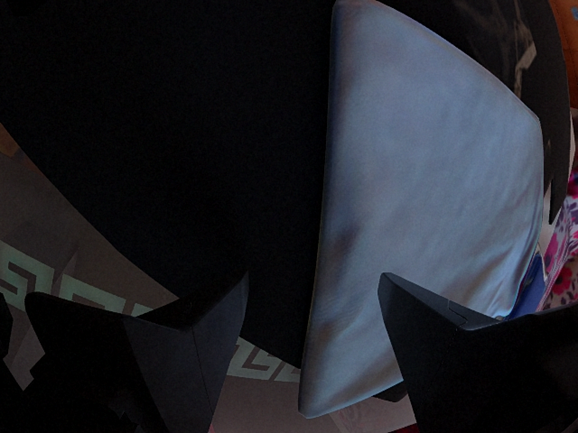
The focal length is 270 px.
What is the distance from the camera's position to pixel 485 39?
0.453 feet

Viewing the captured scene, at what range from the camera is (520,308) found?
284 millimetres

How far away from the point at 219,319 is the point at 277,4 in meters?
0.115

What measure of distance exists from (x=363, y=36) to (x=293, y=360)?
16.7 centimetres

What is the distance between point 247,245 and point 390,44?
0.105m

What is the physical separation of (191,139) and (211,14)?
0.048m

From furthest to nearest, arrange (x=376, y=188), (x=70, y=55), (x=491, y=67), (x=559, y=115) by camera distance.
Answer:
(x=559, y=115), (x=491, y=67), (x=376, y=188), (x=70, y=55)

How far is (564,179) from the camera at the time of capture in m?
0.318

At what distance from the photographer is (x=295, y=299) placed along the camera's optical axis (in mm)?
131

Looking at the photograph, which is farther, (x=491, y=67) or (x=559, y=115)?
(x=559, y=115)

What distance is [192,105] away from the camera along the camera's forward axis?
88 millimetres

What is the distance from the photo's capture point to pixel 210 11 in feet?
0.257

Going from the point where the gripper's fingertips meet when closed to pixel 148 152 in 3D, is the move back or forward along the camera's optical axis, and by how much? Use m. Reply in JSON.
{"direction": "back", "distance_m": 0.021}

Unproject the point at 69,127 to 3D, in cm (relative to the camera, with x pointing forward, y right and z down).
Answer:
(7.1, -7.7, -3.1)

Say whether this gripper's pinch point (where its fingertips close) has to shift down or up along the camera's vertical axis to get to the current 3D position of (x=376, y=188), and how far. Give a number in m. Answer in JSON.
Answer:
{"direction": "up", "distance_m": 0.039}

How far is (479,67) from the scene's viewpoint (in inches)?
4.75

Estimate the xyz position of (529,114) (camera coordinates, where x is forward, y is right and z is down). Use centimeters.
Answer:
(16.6, 21.4, -9.1)

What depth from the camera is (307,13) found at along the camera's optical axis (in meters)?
0.092

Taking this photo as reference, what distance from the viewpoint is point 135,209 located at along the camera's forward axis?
0.090 meters

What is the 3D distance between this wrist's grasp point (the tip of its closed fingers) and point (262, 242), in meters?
0.028

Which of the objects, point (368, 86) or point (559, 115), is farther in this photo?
point (559, 115)

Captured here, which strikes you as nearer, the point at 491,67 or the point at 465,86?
the point at 465,86

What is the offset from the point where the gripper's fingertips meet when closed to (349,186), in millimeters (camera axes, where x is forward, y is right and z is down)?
(0, 14, -39)

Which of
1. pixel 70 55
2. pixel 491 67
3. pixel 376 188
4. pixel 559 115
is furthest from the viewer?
pixel 559 115

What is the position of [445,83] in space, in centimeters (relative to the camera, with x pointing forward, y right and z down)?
(11.0, 7.8, -6.7)

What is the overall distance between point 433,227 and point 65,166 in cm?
16.9

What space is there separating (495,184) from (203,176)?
185mm
